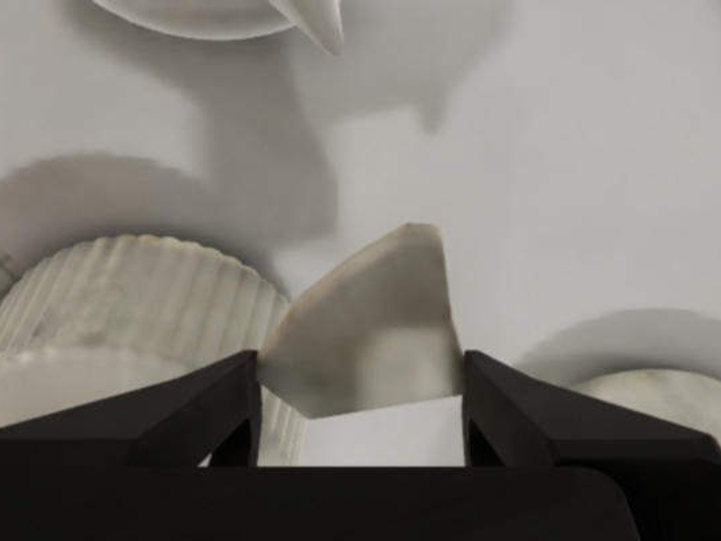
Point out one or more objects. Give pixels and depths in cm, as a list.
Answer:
- off-white wedge [369,310]: 16.6 cm

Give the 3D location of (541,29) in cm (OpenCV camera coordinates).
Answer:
(3.8, -5.0, 20.4)

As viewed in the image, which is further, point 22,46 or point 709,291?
point 709,291

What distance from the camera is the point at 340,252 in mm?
234

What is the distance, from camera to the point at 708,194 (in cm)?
22.3

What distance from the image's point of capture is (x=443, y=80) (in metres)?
0.210

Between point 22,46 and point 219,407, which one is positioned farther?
point 22,46

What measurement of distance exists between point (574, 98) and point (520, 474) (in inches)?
5.12

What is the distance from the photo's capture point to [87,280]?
0.712 ft

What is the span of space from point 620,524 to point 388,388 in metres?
0.086

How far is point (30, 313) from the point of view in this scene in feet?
0.698

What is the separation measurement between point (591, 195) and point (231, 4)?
0.098 metres

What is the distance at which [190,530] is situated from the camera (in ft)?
0.312

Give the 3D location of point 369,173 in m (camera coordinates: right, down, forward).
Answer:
(0.002, -0.022, 0.223)

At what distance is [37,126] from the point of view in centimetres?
21.9

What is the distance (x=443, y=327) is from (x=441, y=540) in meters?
0.078

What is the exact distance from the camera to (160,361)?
0.648 ft

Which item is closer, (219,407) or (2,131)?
(219,407)
